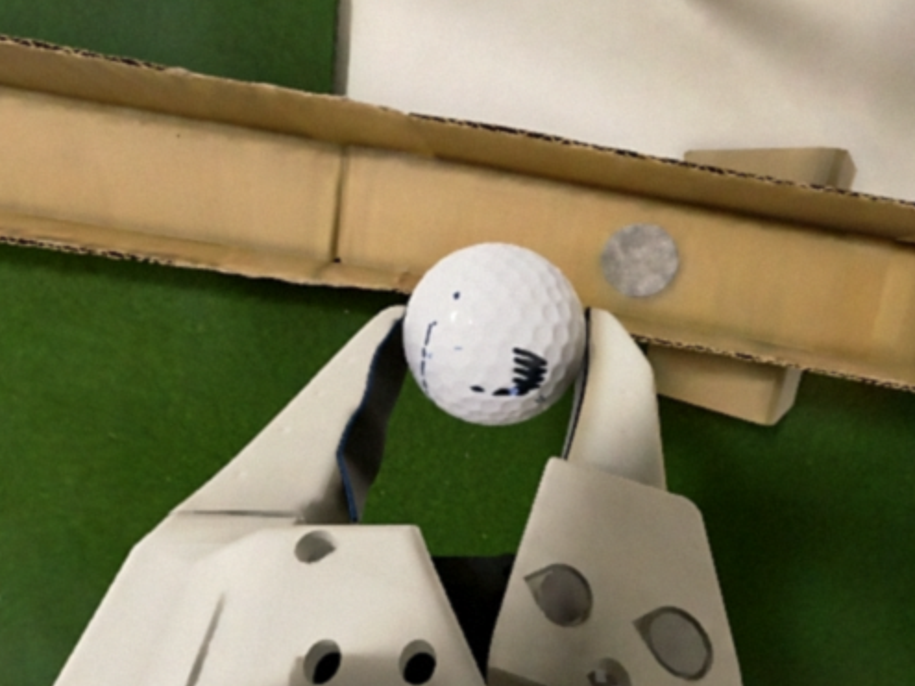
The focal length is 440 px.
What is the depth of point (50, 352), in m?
0.20
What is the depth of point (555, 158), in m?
0.15
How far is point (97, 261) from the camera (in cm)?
19.0
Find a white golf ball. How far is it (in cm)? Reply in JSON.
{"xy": [470, 355], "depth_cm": 8.5}
